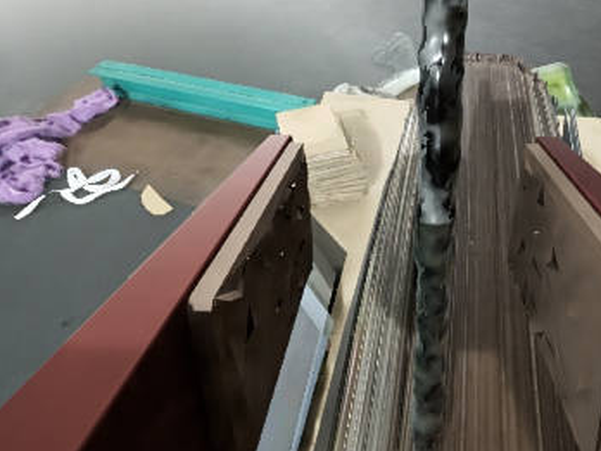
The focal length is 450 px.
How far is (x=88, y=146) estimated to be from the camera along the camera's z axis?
4.702 feet

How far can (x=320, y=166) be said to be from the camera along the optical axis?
0.321m

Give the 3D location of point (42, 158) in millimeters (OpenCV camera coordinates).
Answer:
(-682, -193, 1362)

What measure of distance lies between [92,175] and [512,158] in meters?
1.305

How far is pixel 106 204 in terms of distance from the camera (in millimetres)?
1257

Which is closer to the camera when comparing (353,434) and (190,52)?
(353,434)

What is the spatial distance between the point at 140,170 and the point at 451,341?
50.31 inches

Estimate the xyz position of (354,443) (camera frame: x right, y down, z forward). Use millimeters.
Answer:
(21, 79, 168)

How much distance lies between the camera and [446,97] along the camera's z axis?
6.2cm

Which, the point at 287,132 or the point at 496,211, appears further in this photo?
the point at 287,132

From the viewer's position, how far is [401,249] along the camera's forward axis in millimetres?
213

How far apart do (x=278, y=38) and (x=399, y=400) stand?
1.802 metres

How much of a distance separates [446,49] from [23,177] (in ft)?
4.779

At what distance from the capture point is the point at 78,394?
0.100 feet

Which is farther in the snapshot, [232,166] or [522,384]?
[232,166]

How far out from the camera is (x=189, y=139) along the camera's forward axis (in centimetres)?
139.7

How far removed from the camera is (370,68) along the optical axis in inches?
61.10
